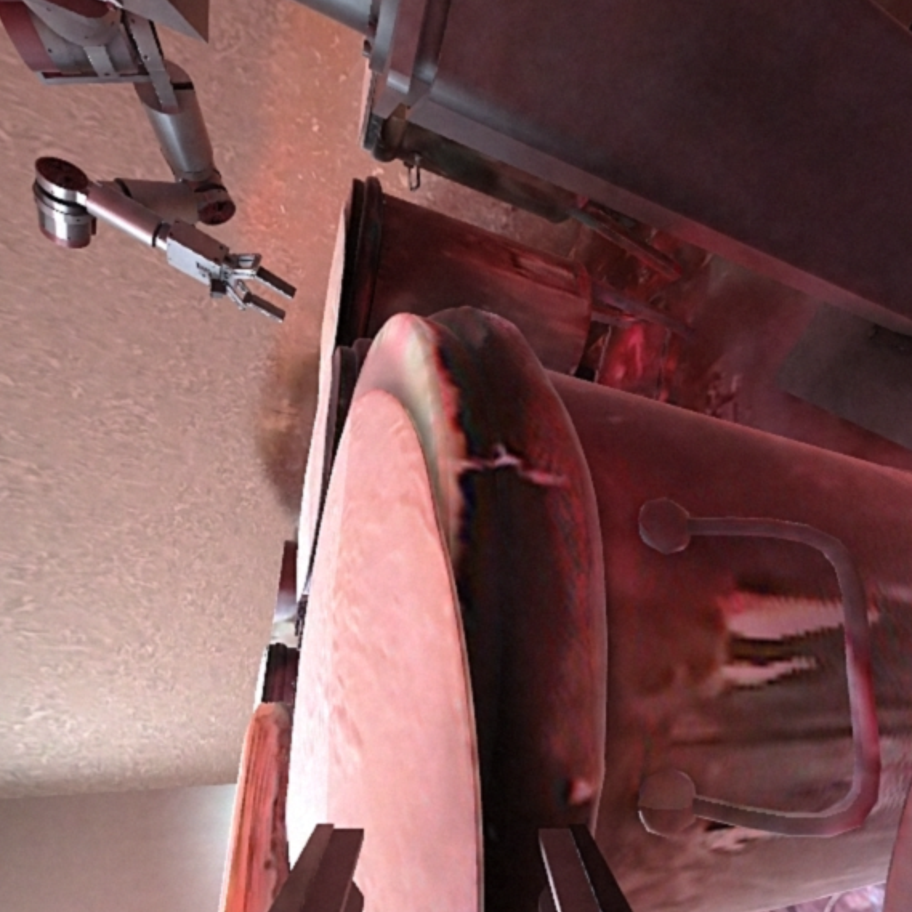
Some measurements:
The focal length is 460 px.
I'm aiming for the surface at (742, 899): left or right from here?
right
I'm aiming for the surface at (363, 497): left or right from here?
left
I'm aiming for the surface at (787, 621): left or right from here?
right
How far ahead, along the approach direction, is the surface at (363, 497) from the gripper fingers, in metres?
0.099
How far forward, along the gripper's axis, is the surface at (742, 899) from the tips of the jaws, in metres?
0.105
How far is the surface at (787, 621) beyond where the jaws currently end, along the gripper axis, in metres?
0.086
